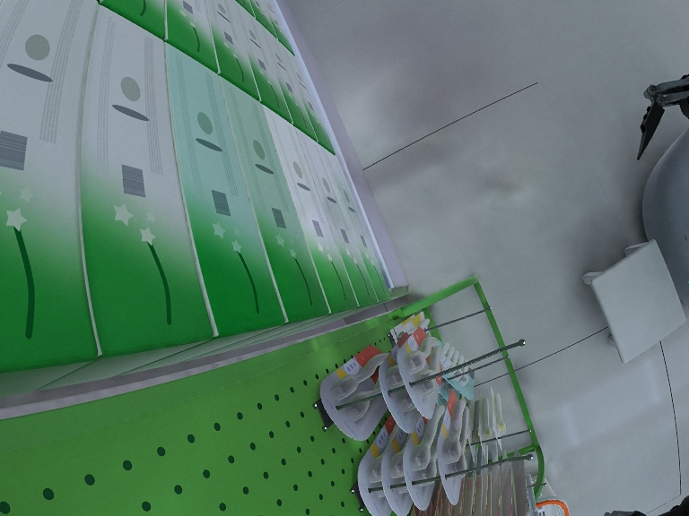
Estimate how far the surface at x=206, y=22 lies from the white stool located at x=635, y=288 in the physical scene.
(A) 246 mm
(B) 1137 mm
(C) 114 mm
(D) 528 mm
(B) 1137 mm
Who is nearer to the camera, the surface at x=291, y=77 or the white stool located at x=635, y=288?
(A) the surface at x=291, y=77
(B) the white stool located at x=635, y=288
(B) the white stool located at x=635, y=288
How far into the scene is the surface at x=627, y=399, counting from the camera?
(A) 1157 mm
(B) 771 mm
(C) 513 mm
(B) 771 mm
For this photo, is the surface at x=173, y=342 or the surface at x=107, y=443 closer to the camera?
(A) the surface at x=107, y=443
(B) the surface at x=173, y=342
(A) the surface at x=107, y=443
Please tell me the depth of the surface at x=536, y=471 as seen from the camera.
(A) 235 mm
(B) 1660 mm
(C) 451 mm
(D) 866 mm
(D) 866 mm
